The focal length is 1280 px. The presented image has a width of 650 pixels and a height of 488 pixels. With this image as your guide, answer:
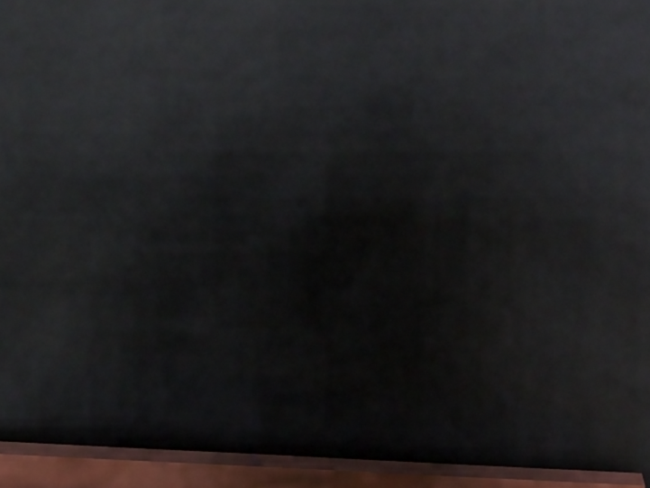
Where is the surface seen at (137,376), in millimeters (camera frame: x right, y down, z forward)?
(-13, 9, 90)

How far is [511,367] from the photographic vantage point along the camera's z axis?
0.297 ft

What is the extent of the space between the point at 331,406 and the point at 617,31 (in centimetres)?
3.3

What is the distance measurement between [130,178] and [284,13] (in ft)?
0.051

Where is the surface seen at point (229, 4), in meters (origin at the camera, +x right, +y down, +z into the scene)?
(-0.006, -0.016, 0.086)

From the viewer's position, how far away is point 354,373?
9.0 centimetres

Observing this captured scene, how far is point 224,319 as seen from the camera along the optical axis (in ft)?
0.293

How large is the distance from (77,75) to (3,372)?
0.021m

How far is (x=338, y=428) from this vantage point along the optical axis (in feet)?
0.298

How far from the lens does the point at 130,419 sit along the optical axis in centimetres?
9.0

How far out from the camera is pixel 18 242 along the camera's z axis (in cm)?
8.8

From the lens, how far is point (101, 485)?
8.3 cm

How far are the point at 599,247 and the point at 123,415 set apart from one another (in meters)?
0.035

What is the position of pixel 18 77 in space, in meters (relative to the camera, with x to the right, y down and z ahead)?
(-0.021, -0.011, 0.086)

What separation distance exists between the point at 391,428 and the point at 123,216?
0.024 m

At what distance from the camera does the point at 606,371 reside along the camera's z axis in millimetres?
91

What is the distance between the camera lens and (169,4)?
8.6 cm
